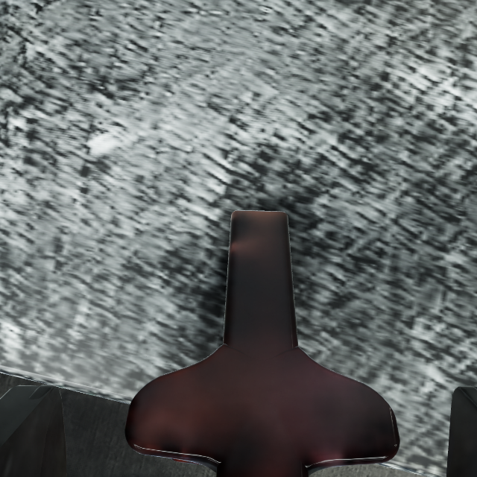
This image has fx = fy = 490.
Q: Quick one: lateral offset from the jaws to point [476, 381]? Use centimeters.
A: 5.0 centimetres right
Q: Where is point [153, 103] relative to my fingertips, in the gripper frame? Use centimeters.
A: 2.3 centimetres left; 5.9 centimetres up; 4.4 centimetres forward
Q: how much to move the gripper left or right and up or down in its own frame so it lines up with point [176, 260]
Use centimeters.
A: 1.7 centimetres left; 2.3 centimetres up
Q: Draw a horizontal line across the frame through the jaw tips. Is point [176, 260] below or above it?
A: above
